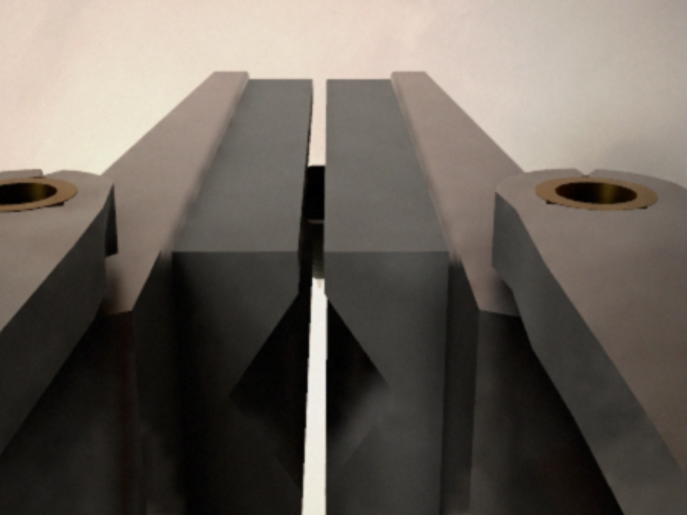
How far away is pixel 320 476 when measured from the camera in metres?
0.174

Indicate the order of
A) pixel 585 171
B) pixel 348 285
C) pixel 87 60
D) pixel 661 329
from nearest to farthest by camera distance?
pixel 661 329
pixel 348 285
pixel 585 171
pixel 87 60

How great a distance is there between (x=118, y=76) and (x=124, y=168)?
0.144 meters

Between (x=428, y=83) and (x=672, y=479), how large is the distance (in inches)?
3.42

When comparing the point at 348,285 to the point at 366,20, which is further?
the point at 366,20

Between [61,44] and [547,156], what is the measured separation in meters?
0.111

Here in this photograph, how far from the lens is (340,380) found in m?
0.077

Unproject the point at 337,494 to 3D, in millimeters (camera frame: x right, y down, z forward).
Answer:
(0, 15, 66)

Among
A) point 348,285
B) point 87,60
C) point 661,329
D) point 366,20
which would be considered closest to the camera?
point 661,329

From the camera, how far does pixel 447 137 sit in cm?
8.5

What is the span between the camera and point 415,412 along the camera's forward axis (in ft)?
0.209

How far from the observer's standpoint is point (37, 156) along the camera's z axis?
21.4 cm

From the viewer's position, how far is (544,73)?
0.180 meters

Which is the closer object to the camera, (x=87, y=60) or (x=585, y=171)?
(x=585, y=171)

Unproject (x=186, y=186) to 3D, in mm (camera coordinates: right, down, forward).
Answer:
(-11, -5, 70)

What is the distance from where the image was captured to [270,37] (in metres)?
0.202

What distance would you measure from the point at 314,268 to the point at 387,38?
0.078 meters

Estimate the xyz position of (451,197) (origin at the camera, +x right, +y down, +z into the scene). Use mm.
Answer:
(7, -4, 68)

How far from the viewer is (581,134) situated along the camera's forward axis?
17.5 cm

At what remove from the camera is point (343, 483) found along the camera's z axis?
0.215ft

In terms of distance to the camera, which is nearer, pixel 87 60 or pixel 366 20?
pixel 366 20
